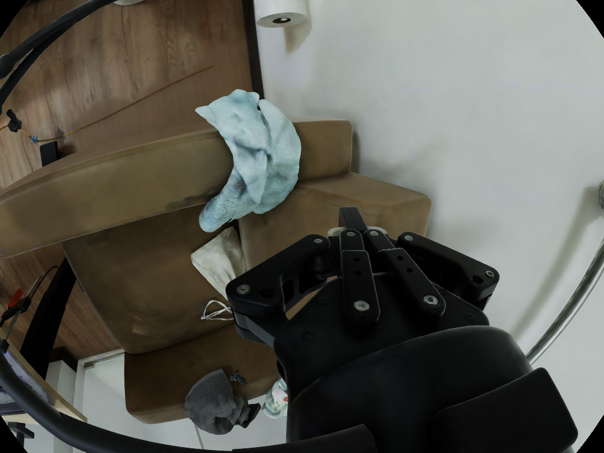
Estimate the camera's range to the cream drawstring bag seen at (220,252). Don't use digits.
Sixty centimetres
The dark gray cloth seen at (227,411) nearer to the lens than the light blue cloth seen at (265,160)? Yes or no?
No
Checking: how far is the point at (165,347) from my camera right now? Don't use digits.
Sixty-nine centimetres
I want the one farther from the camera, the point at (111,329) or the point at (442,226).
The point at (111,329)
